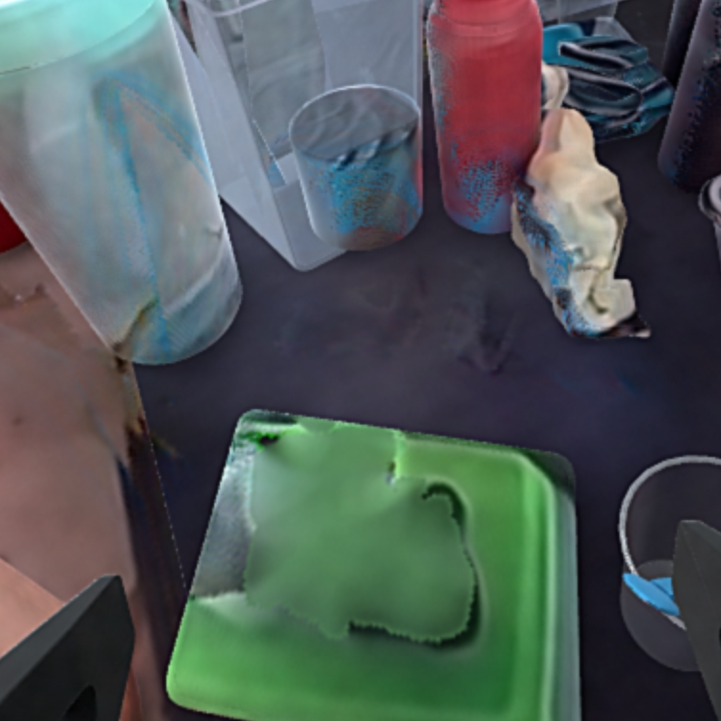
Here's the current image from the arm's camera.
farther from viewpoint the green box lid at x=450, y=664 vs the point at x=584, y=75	point at x=584, y=75
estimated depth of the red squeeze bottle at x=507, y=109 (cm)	36.3
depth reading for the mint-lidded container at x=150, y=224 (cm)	33.3
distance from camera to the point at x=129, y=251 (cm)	33.9
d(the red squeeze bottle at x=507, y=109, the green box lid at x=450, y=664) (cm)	27.6
